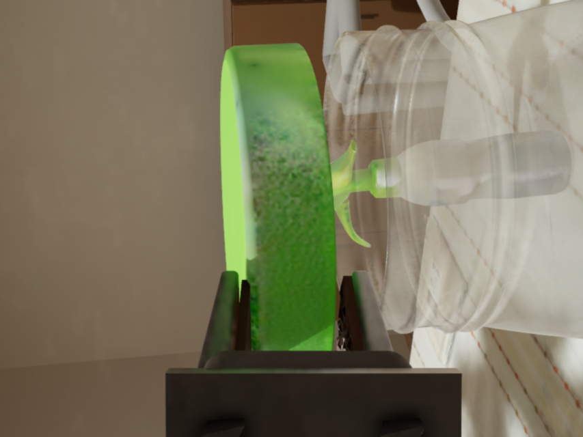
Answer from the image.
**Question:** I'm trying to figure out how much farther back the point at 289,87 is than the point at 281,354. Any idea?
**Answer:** ~10 centimeters

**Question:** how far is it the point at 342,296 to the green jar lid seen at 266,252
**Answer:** ~2 centimeters

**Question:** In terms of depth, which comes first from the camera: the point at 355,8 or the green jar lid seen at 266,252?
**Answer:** The green jar lid seen at 266,252

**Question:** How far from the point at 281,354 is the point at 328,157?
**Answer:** ~9 centimeters

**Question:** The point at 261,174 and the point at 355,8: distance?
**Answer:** ~173 centimeters

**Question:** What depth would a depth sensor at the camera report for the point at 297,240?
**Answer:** ~17 centimeters

